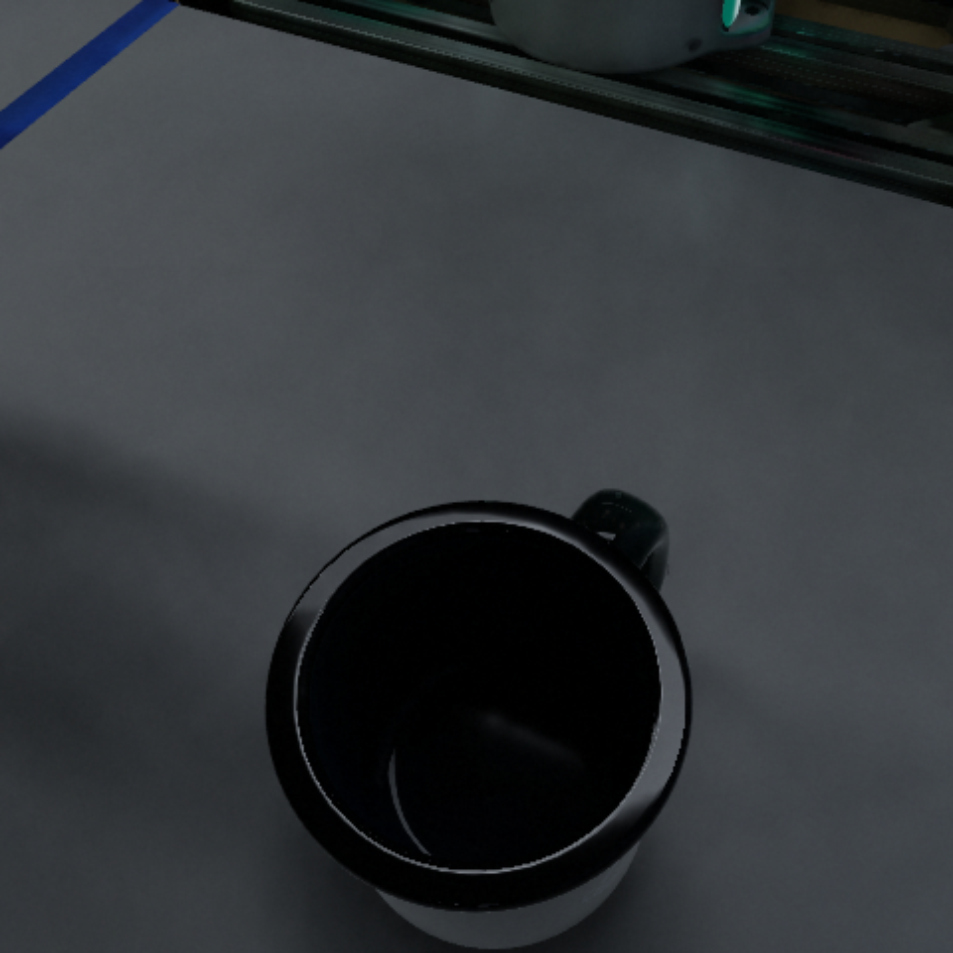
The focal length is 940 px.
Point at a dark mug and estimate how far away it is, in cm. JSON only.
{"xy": [529, 711], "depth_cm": 30.5}
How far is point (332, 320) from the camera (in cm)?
42.2
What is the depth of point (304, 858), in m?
0.293
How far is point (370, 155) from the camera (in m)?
0.487
